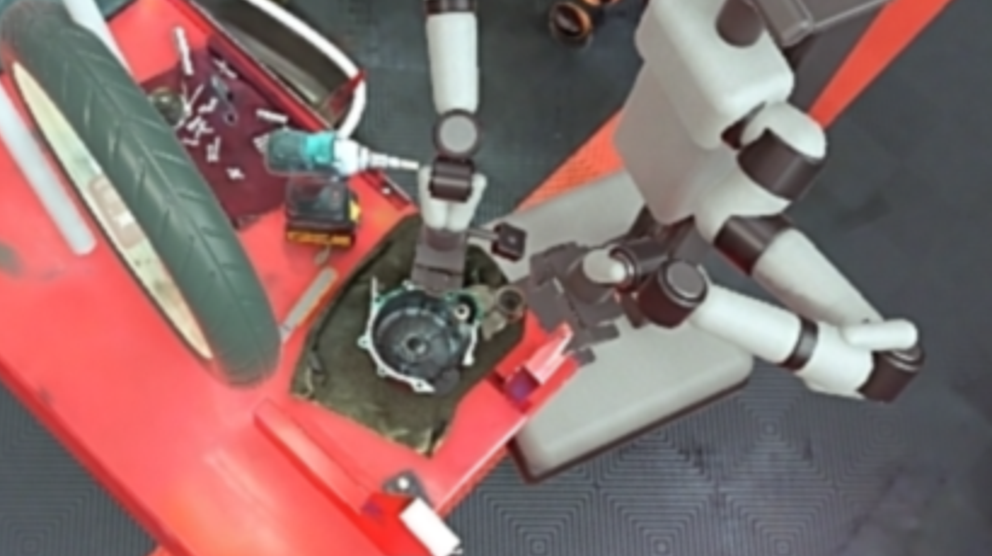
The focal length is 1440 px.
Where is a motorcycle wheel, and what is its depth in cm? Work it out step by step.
Position in the image: (49, 61)
Opposite edges: (16, 2), (269, 381)
Size in pixels = √((269 - 16)² + (381 - 2)²) = 456 px
True size ≈ 54.7 cm
Distance = focal length × true size / size in pixels = 1440 × 54.7 / 456 = 172.7 cm
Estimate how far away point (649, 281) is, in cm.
163.5
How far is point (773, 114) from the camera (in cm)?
175.3
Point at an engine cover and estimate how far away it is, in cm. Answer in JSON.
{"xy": [431, 349], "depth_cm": 213.5}
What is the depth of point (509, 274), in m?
2.702
